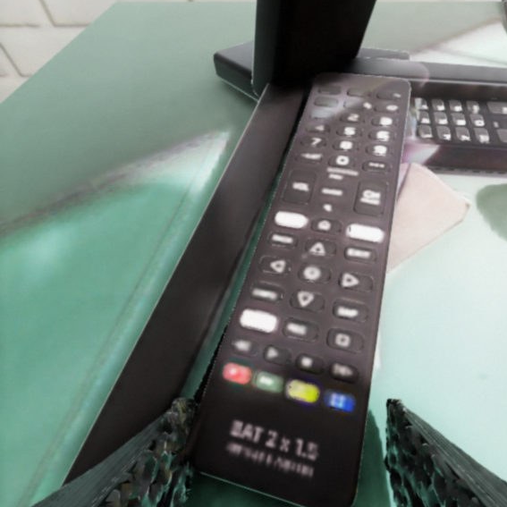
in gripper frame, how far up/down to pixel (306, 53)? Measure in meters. Up 0.118 m.
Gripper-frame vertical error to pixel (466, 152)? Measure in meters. Up 0.072 m.
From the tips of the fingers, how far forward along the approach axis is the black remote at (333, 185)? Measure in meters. 0.052 m.
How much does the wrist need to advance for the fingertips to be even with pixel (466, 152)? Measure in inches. 3.7 in.
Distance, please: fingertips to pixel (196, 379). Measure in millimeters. 32 mm.
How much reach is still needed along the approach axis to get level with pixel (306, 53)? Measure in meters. 0.111 m.
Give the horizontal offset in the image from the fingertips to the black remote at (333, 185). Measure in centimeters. Right 1.6 cm.
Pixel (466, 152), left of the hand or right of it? Right.
